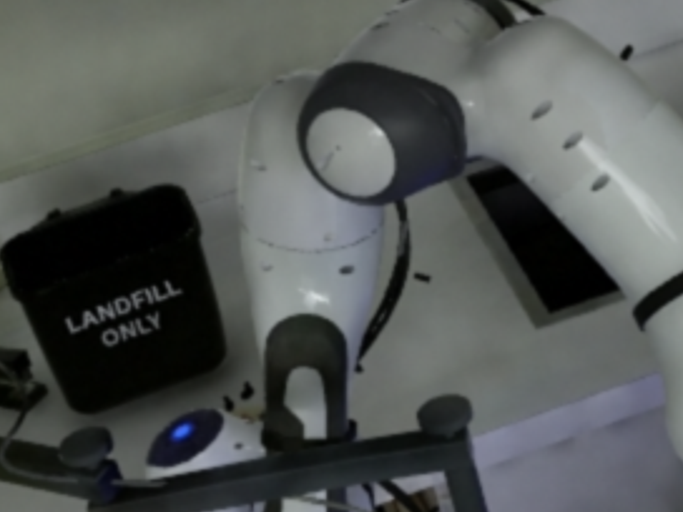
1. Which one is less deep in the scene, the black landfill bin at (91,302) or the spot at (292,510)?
The spot at (292,510)
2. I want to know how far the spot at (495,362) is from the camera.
2.45 m
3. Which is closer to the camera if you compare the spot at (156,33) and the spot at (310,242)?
The spot at (310,242)
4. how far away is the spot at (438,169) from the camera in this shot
1.78 m
